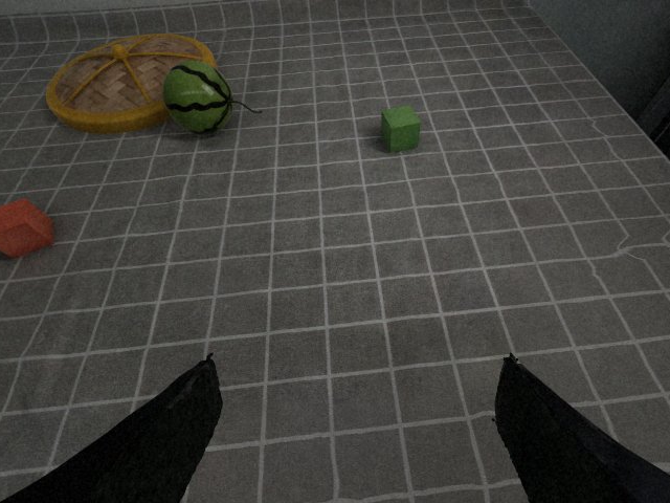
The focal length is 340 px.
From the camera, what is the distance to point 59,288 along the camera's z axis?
0.320 meters

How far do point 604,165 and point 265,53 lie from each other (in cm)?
48.6

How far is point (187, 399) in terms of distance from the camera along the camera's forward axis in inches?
3.88

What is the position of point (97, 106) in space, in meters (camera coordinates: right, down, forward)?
(-0.291, -0.180, 0.445)

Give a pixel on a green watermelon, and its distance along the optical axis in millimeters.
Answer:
[200, 102], 380 millimeters

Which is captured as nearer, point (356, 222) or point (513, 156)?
point (356, 222)

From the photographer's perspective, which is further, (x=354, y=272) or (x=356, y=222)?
(x=356, y=222)

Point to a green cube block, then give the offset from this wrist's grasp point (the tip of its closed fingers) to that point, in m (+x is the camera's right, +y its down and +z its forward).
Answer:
(393,125), offset (0.056, -0.179, 0.248)

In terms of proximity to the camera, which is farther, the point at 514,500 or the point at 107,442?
the point at 514,500

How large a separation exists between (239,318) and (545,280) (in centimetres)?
26.4

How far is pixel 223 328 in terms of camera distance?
0.937ft

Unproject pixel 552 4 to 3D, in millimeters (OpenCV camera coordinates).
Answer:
(390, -441, 581)

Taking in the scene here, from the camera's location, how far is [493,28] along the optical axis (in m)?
0.531

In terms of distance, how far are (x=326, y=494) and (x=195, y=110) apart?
0.379 meters

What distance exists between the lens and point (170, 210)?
1.198 feet

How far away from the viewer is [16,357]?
28.5 cm

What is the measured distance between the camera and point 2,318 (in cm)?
31.1

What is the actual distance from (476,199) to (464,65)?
0.258 metres

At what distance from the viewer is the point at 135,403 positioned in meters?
0.260
